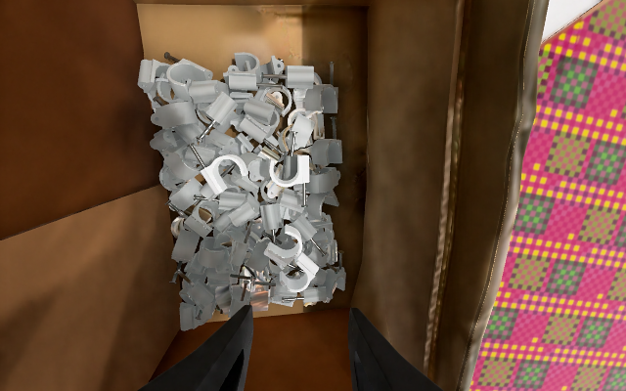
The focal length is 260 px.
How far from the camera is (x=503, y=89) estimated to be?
68 millimetres

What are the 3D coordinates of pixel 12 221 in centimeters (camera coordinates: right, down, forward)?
(-9.6, 0.8, 8.3)

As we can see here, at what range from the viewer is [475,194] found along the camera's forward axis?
80 mm

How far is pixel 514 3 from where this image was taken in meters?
0.064

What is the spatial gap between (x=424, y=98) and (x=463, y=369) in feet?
0.299

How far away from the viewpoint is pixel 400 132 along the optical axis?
11.9cm

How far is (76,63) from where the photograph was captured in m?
0.108

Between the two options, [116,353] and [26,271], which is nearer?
[26,271]

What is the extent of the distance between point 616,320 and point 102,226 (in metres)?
1.058

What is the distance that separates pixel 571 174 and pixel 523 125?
0.703m

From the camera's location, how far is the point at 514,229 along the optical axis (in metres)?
0.571

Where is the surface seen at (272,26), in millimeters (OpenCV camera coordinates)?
(-26, -106, 165)

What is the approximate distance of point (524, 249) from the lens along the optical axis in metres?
0.585

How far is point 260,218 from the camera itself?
7.30 inches

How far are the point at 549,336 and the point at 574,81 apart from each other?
0.591 meters

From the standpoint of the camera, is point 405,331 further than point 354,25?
No

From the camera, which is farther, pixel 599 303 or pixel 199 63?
pixel 599 303
